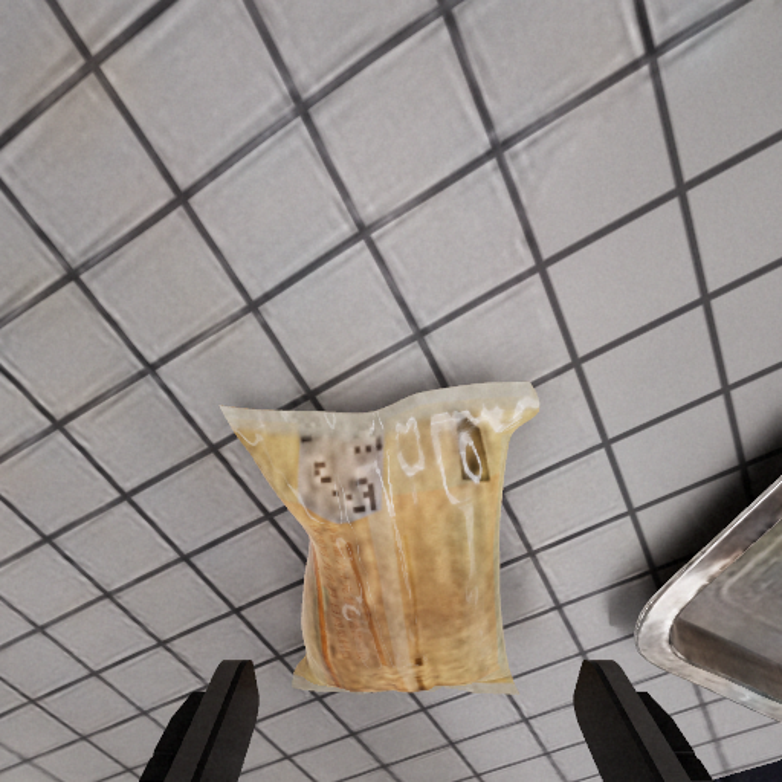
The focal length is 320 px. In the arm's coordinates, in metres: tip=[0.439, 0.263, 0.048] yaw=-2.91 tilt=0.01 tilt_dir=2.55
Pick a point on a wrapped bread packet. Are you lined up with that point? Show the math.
Wrapped bread packet: at (417, 536)
Going straight down, the gripper lands at: (410, 590)
Offset right in the picture ~ 0.001 m
Offset up in the picture ~ 0.022 m
Picture right, in the arm's axes = (cos(yaw), sin(yaw)) = (cos(-2.91), sin(-2.91)) = (-0.973, -0.230)
Picture up, in the arm's axes = (-sin(yaw), cos(yaw)) = (0.230, -0.973)
Move = offset right * picture right + offset up * picture up = 0.001 * (-0.973, -0.230) + 0.022 * (0.230, -0.973) = (0.004, -0.022) m
Target = tip + move = (0.439, 0.263) + (0.004, -0.022) = (0.443, 0.241) m
Length of the move = sqrt(0.004**2 + (-0.022)**2) = 0.022 m
Lined up (within 0.02 m)? 0.022 >= 0.02, so no
